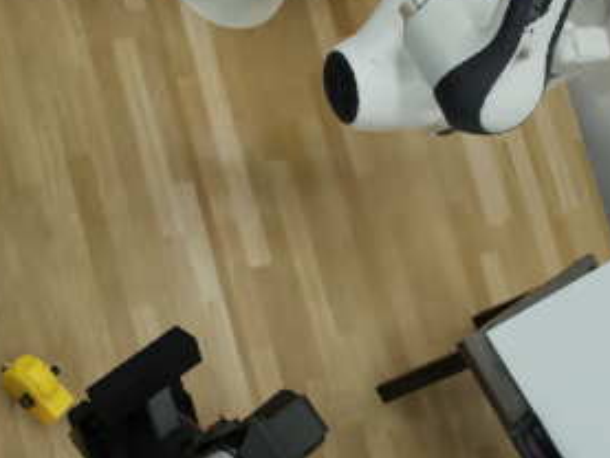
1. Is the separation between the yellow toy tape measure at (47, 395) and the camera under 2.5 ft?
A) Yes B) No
B)
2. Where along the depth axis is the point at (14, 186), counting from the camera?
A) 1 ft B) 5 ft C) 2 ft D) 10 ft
B)
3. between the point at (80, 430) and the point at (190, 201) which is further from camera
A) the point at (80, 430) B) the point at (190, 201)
B)
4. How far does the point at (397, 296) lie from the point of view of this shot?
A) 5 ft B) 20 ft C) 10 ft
A)
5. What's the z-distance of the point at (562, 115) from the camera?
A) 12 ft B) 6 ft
B)
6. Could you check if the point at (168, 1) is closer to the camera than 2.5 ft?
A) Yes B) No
B)
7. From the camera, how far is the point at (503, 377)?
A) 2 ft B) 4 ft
B)
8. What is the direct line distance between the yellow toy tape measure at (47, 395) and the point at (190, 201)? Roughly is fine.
1 ft
